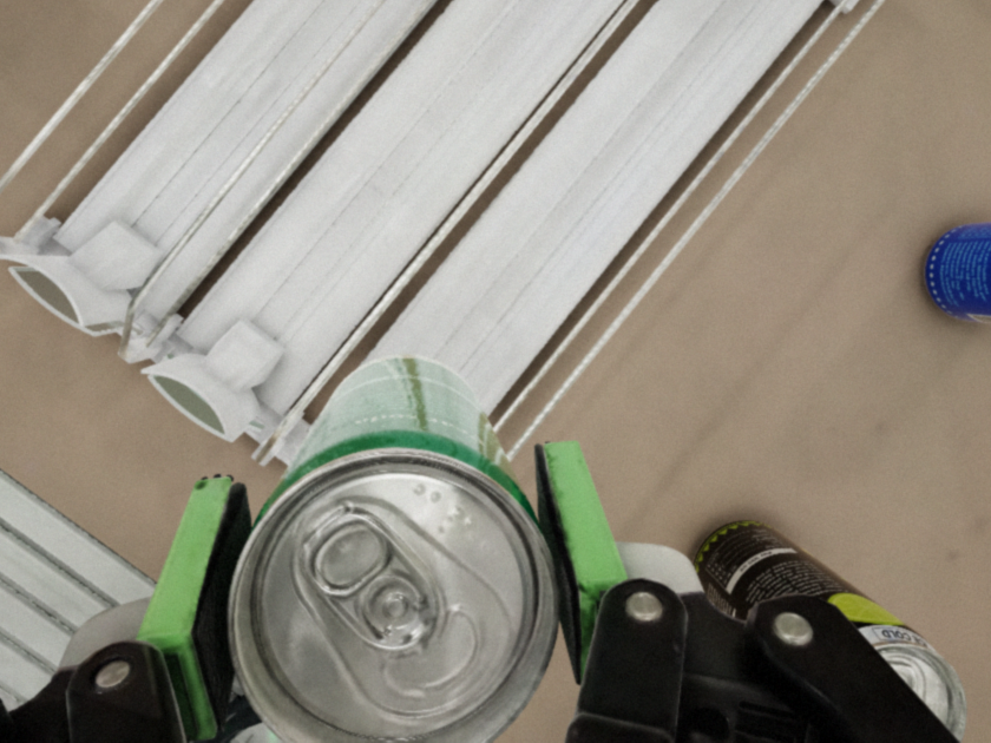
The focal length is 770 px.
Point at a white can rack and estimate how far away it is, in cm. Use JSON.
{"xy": [103, 244], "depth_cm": 35.2}
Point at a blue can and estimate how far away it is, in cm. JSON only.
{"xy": [984, 276], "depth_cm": 36.1}
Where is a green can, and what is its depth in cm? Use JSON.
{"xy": [438, 534], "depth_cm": 12.1}
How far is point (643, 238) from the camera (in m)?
0.40
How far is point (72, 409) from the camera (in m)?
0.38
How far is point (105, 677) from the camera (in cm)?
10.1
